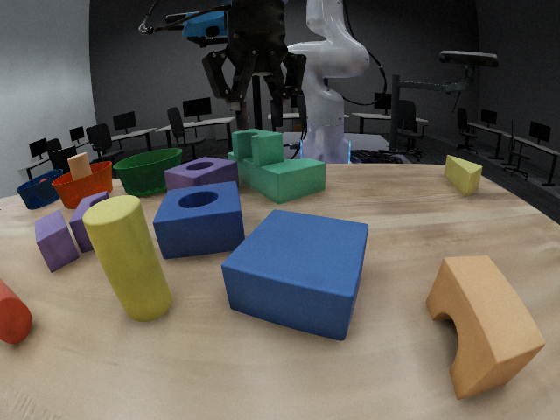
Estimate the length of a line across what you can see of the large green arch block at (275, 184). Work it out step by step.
Real span ≈ 5.1 cm
Edge pixels: (274, 202), (277, 162)
Apparent span = √((277 − 274)² + (202 − 162)²) = 40 px
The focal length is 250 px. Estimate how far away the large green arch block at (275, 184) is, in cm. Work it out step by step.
Distance from the camera = focal length × real span ÷ apparent span = 250 × 5.1 ÷ 40 = 31.9 cm
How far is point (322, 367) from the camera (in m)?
0.111
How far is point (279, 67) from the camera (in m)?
0.277
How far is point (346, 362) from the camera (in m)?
0.111
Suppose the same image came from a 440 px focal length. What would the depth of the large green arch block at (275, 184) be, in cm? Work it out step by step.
Distance from the camera = focal length × real span ÷ apparent span = 440 × 5.1 ÷ 40 = 56.1 cm
